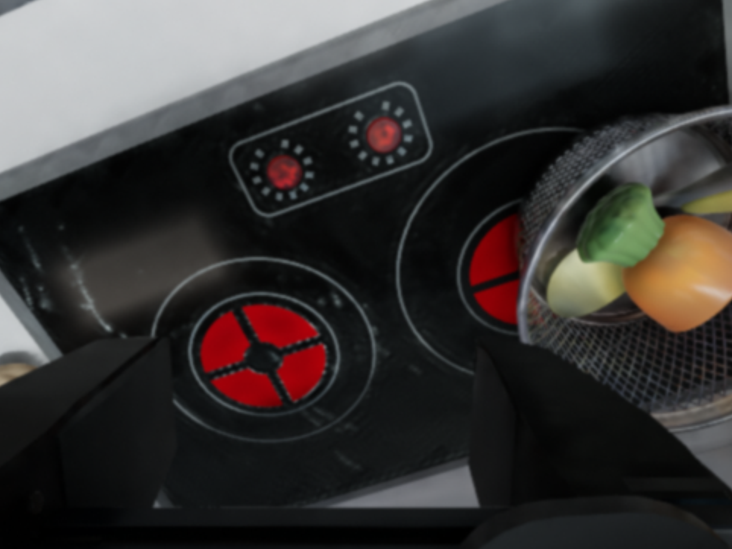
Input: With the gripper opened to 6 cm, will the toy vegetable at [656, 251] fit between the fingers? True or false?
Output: True
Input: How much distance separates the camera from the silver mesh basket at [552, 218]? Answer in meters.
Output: Approximately 0.161 m.
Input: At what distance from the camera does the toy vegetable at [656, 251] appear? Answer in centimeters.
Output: Maybe 18.9 cm.
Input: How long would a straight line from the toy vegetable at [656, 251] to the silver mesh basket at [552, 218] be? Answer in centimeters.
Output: Straight line: 5.3 cm.
